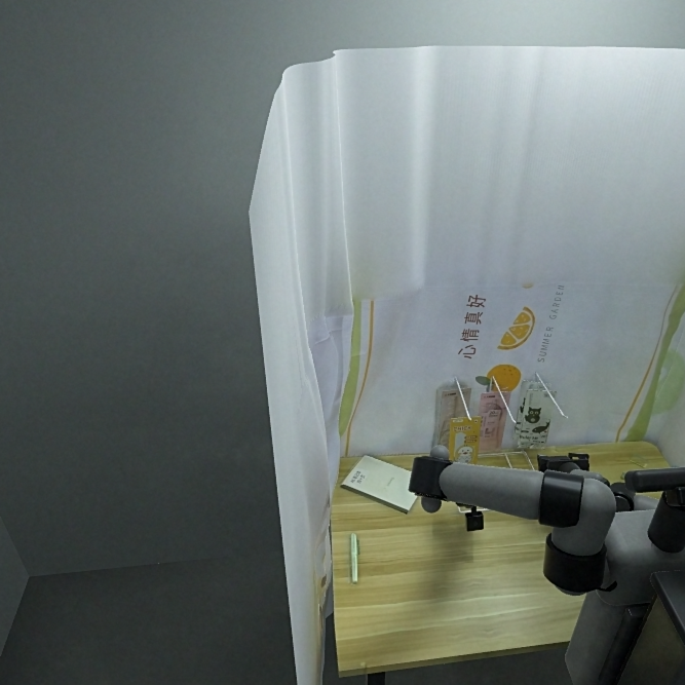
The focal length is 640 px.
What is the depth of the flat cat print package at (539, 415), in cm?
177.1
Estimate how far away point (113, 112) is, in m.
1.501
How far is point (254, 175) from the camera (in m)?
1.636
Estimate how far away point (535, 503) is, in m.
1.003
